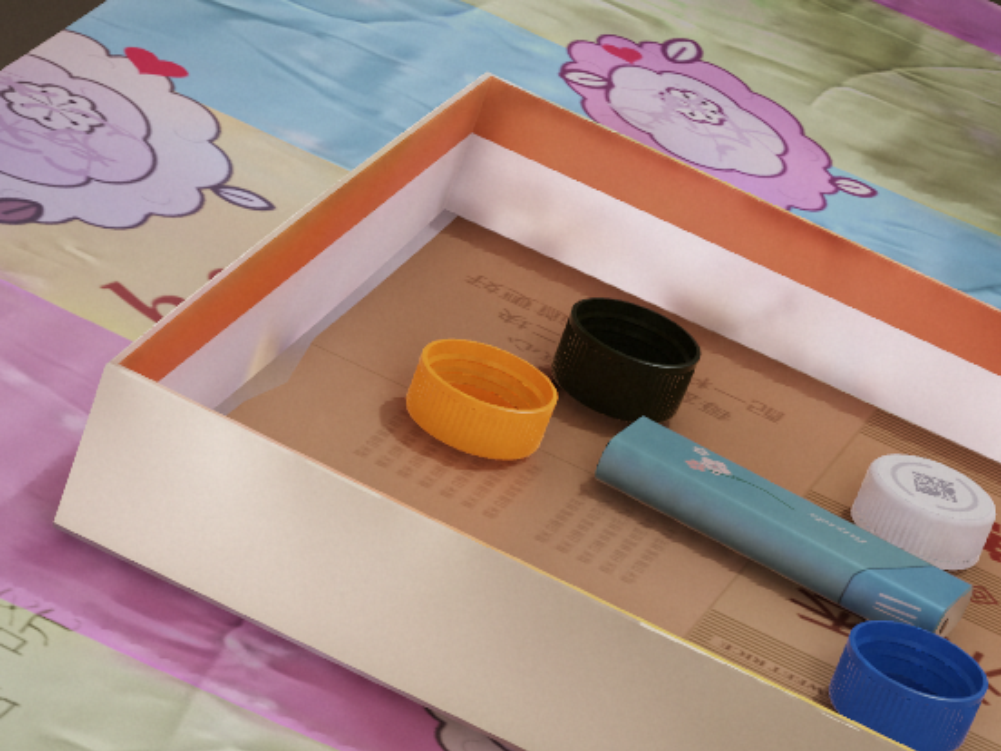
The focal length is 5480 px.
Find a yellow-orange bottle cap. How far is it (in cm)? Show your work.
Location: (481, 403)
Edge pixels: (414, 373), (547, 425)
Span in pixels = √((547 − 414)² + (425 − 373)²) = 143 px
True span ≈ 3.0 cm
Distance = focal length × true span / span in pixels = 5480 × 3.0 / 143 = 115.0 cm
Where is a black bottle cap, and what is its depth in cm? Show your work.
Location: (593, 361)
Edge pixels: (560, 337), (688, 385)
Span in pixels = √((688 − 560)² + (385 − 337)²) = 137 px
True span ≈ 3.0 cm
Distance = focal length × true span / span in pixels = 5480 × 3.0 / 137 = 120.0 cm
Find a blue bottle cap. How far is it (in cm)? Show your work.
Location: (938, 697)
Edge pixels: (842, 653), (975, 715)
Span in pixels = √((975 − 842)² + (715 − 653)²) = 147 px
True span ≈ 3.0 cm
Distance = focal length × true span / span in pixels = 5480 × 3.0 / 147 = 111.8 cm
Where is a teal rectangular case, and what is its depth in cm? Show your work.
Location: (827, 565)
Edge pixels: (609, 442), (957, 622)
Span in pixels = √((957 − 609)² + (622 − 442)²) = 392 px
True span ≈ 8.3 cm
Distance = focal length × true span / span in pixels = 5480 × 8.3 / 392 = 116.0 cm
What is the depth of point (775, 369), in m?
1.26
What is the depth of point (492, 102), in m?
1.27
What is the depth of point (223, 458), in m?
1.06
